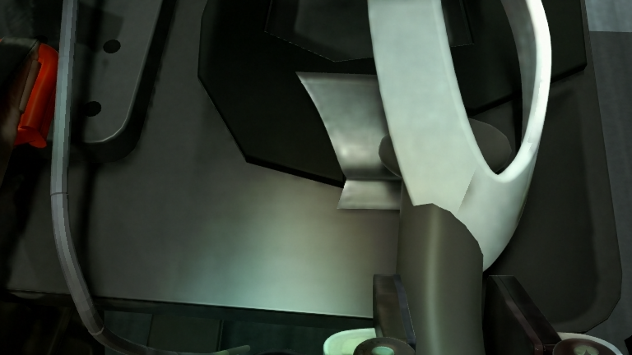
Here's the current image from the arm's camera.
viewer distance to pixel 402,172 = 17.2 centimeters
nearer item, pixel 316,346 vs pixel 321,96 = Pixel 321,96
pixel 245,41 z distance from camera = 22.4 centimeters
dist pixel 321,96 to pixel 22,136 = 9.2 centimeters
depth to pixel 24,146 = 20.3 centimeters
